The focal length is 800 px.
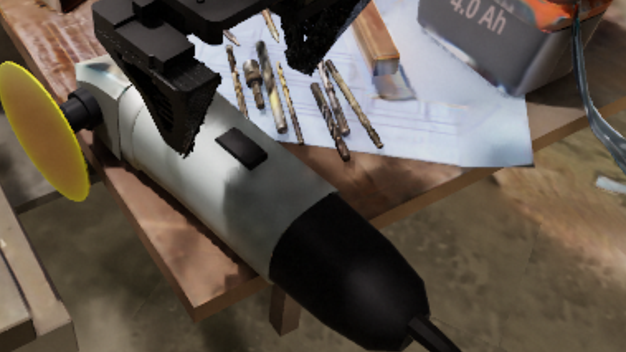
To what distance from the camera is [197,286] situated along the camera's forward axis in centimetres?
46.8

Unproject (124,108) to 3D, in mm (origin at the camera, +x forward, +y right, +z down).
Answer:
(476, -115, -41)

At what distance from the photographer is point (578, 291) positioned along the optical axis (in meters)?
1.606

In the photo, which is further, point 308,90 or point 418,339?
point 308,90

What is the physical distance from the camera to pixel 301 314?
1.491m

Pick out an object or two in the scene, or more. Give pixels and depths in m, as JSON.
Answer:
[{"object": "grey angle grinder", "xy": [329, 243], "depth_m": 0.427}]

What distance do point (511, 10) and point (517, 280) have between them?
1.116m

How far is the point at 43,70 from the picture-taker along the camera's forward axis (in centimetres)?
58.1

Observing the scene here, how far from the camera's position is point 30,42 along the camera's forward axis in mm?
601

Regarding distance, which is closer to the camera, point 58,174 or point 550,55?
point 58,174

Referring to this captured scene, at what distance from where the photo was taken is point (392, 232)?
5.413 feet

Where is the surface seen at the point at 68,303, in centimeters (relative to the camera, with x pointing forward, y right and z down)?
(144.2, -44.9, 23.5)

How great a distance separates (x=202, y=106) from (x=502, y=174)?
1.511m

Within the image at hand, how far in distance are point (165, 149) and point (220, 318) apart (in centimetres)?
103.7

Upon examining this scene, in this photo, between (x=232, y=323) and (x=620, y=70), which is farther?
(x=232, y=323)

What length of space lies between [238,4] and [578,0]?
0.303 metres

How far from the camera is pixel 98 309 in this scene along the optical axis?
1.441 meters

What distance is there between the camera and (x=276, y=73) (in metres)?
0.600
